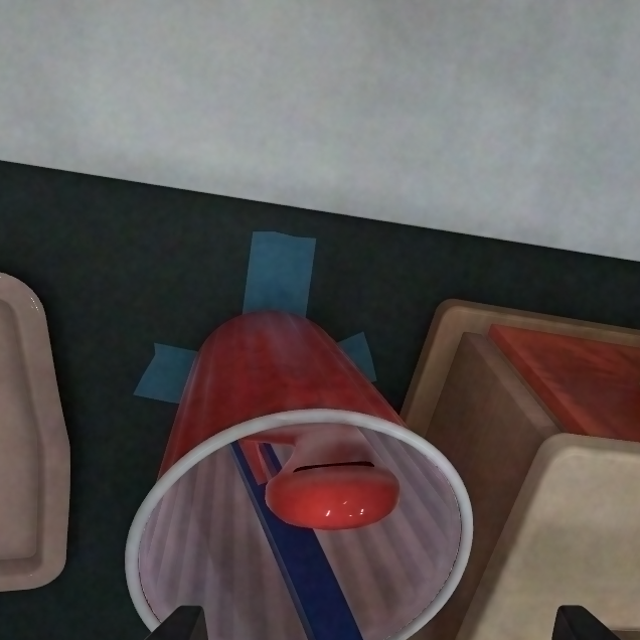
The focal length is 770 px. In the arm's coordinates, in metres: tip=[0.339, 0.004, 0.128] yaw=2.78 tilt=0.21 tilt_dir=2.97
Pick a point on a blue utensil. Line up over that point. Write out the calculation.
Blue utensil: pixel (325, 630)
Going straight down, the gripper lands at: (334, 466)
Gap right in the picture: about 0.000 m
Gap up in the picture: about -0.074 m
Picture right, in the arm's axes = (cos(yaw), sin(yaw)) = (cos(2.78), sin(2.78)) = (-0.935, 0.354)
Picture up, in the arm's axes = (-sin(yaw), cos(yaw)) = (-0.354, -0.935)
Move = gap right * picture right + gap up * picture up = 0.000 * (-0.935, 0.354) + (-0.074) * (-0.354, -0.935) = (0.026, 0.069) m
New position = tip + move = (0.339, 0.004) + (0.026, 0.069) = (0.365, 0.073) m
Length of the move = sqrt(0.026^2 + 0.069^2) = 0.074 m
Lined up to begin with (within 0.02 m)? 0.074 >= 0.02, so no
